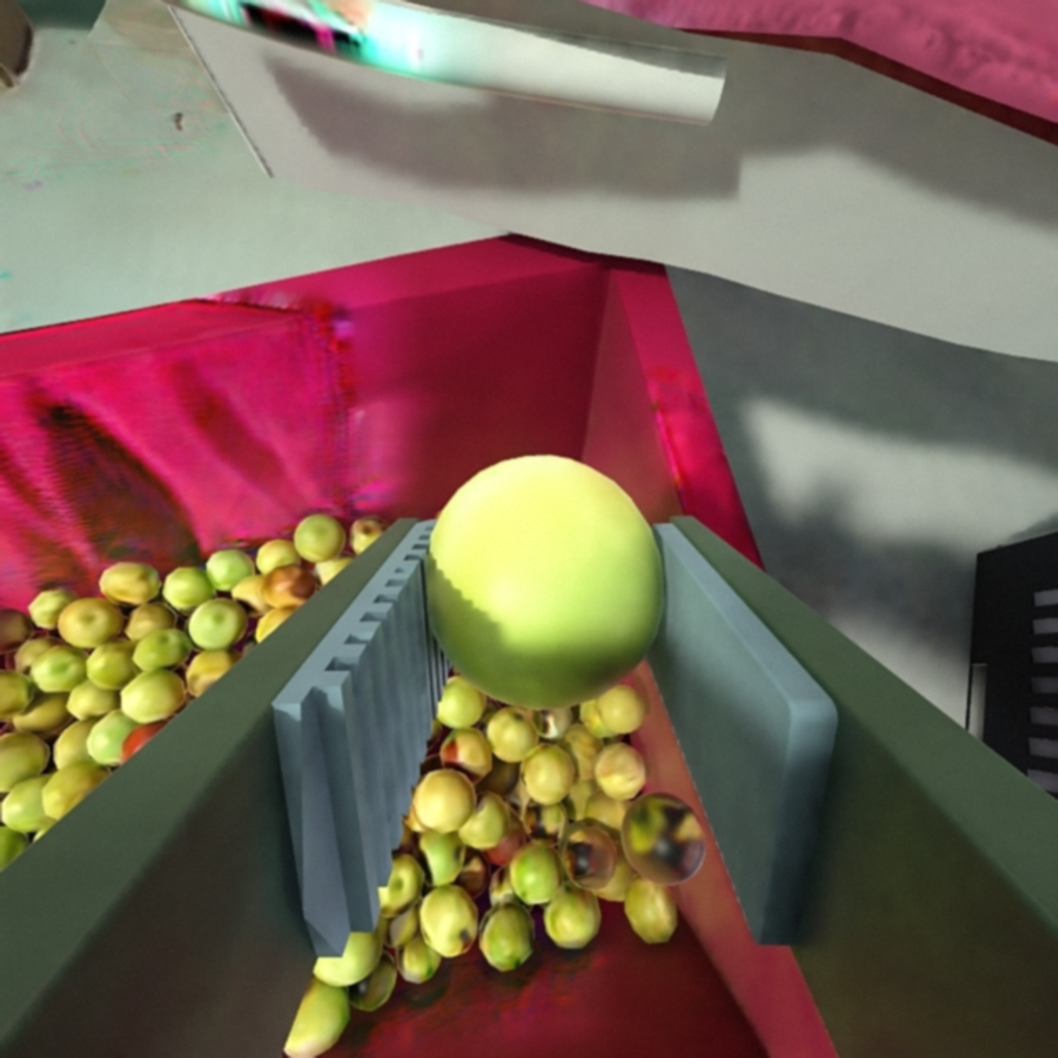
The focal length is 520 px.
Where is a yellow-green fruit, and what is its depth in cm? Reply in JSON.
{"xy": [564, 588], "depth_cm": 5.8}
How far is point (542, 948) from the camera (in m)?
0.320
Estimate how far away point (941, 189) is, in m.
0.122
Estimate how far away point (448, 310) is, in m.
0.196
